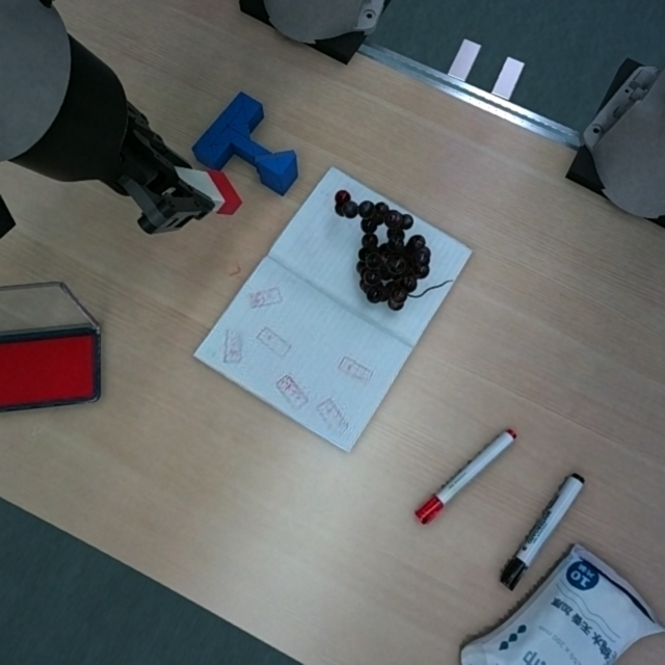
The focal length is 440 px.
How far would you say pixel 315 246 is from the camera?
1.771ft

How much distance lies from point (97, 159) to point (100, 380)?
12.56 inches

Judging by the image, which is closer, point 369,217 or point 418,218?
point 369,217

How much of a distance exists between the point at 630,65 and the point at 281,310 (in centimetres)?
58.4

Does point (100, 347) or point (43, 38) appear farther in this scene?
point (100, 347)

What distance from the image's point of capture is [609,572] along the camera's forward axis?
18.34 inches

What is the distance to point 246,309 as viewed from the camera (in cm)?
52.0

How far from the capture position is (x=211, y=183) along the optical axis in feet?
1.30

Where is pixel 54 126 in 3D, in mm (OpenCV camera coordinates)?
(-137, -102, 218)

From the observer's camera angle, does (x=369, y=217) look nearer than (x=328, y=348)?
Yes

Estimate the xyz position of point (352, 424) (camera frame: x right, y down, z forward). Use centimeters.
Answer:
(2.3, 10.4, 49.7)

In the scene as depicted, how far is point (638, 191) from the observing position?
53.6 centimetres

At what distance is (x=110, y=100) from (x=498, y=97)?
1.929 ft

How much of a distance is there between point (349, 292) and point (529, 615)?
1.278ft

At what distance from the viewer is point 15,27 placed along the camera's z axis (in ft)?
0.59

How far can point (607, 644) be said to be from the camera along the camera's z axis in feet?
1.41

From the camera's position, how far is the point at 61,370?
49.4 cm
